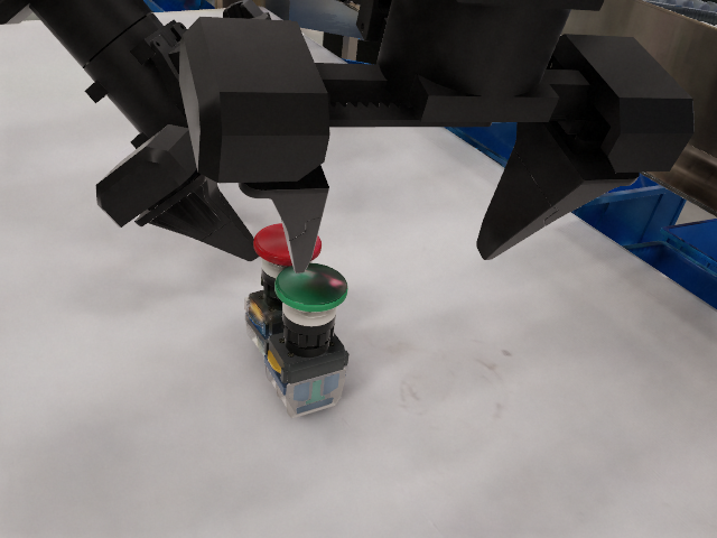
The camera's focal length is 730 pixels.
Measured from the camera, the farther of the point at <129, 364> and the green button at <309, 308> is the point at <129, 364>.
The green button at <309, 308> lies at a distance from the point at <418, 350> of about thirteen centimetres.
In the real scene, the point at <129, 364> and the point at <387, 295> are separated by eighteen centimetres, point to point.
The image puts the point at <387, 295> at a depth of fifty-two centimetres.
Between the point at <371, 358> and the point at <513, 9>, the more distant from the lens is the point at <371, 358>.
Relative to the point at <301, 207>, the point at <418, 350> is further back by twenty-three centimetres.
